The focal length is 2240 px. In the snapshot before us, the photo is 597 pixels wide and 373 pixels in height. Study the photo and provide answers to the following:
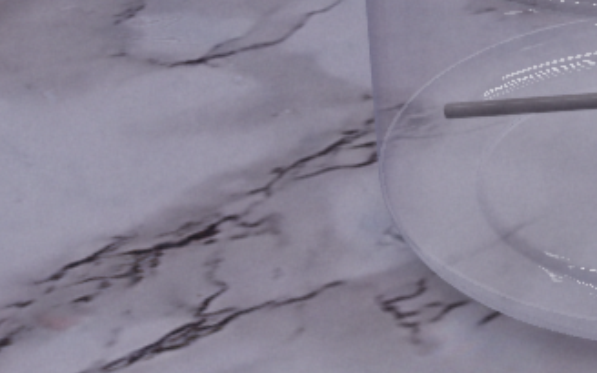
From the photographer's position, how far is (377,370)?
0.926 ft

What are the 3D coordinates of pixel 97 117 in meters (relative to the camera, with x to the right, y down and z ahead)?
(-0.031, -0.011, 0.342)

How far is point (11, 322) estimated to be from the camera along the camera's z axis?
29.8 cm

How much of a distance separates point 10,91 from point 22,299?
58 mm

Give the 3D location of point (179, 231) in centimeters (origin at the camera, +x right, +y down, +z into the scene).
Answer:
(-1.7, 0.6, 31.3)

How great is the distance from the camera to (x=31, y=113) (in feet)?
1.131

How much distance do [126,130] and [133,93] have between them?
0.036ft

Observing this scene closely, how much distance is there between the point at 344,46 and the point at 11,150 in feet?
0.184

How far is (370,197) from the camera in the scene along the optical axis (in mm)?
316

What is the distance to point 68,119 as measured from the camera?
1.123 feet

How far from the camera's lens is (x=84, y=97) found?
34.8 centimetres

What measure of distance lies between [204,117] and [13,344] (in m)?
0.060

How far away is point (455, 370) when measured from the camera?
0.281 m

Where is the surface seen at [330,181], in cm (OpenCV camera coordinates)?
(0.5, -0.1, 32.1)

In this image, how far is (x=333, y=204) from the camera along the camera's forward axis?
1.035 ft

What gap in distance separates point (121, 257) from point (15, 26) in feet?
0.244

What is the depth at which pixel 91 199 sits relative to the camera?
0.322 m
